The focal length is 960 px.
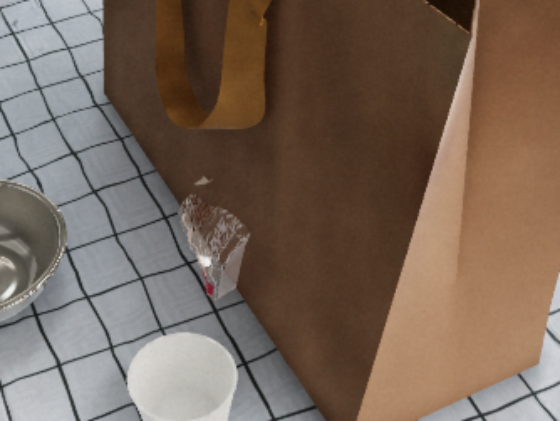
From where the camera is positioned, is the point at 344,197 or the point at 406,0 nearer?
the point at 406,0

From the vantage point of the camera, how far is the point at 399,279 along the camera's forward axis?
476 millimetres

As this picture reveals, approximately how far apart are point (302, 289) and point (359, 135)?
13.4 centimetres

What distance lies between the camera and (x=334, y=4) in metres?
0.45

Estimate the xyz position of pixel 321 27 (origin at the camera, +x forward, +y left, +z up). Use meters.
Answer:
(0.467, -0.019, 0.086)

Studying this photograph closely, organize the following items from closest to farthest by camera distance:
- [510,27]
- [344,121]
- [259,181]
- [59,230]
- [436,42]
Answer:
1. [436,42]
2. [510,27]
3. [344,121]
4. [259,181]
5. [59,230]

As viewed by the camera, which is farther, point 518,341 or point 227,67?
point 518,341

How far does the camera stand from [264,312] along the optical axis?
0.63m

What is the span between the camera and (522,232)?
1.727ft

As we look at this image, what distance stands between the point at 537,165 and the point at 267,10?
0.16m

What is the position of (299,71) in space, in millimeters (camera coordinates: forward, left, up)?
(497, -9, 70)

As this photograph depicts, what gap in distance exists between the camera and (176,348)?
578mm

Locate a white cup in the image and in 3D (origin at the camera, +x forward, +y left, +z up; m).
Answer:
[191,389], at (0.600, 0.055, -0.113)

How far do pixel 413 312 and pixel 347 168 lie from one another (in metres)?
0.09

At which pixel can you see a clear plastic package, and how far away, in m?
(218, 230), 0.647 m

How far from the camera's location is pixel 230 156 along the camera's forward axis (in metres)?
0.61

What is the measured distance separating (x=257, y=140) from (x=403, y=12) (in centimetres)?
17.1

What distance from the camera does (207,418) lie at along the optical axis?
53.3 cm

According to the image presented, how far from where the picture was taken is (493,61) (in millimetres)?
458
